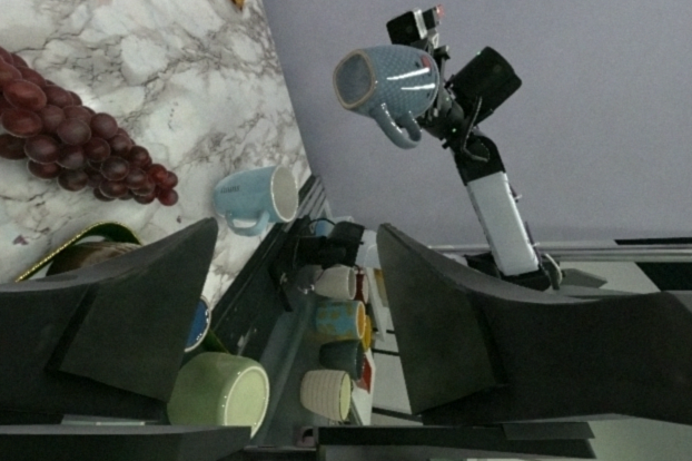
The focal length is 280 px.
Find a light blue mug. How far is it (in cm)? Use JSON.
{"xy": [259, 186], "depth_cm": 37.3}
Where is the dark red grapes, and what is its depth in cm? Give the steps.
Position in the image: (43, 107)
Edge pixels: (8, 160), (55, 83)
Span in pixels = √((55 - 8)² + (160 - 83)²) = 90 px
True span ≈ 6.8 cm
Distance = focal length × true span / span in pixels = 280 × 6.8 / 90 = 21.2 cm
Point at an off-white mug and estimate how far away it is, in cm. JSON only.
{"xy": [342, 283], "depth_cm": 68.3}
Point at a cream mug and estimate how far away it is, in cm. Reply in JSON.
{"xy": [326, 390], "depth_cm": 58.9}
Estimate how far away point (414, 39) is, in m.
0.372
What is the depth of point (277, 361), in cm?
54.5
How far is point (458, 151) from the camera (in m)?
0.400
